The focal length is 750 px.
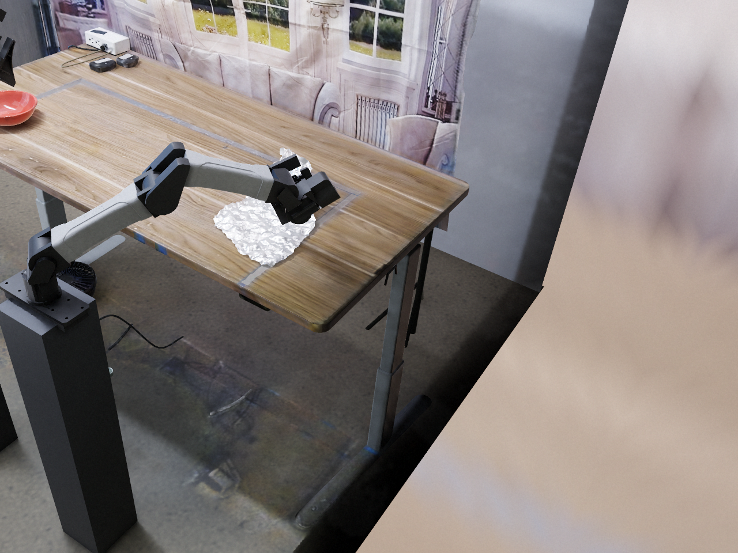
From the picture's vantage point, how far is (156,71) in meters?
2.466

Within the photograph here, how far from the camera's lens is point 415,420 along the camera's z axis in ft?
8.178

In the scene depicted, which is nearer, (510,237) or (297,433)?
(297,433)

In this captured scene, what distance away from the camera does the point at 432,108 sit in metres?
2.050

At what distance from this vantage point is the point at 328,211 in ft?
6.302

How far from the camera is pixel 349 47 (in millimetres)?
2129

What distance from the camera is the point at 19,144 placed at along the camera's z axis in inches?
80.31

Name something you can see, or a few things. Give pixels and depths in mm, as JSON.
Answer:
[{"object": "white power strip", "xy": [115, 45], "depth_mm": 2507}]

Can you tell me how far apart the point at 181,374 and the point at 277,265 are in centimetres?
100.0

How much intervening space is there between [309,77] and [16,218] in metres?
1.634

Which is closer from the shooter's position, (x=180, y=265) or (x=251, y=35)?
(x=251, y=35)

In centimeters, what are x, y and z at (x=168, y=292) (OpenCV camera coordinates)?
(-77.2, 6.1, 288.0)

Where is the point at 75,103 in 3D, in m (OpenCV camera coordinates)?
(-0.884, -0.521, 2.248)

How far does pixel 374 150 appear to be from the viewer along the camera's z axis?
7.169ft

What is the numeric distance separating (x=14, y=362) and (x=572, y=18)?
1948 mm

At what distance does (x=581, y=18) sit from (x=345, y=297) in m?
1.385

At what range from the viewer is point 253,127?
222.9 cm

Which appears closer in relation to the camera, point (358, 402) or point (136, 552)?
point (136, 552)
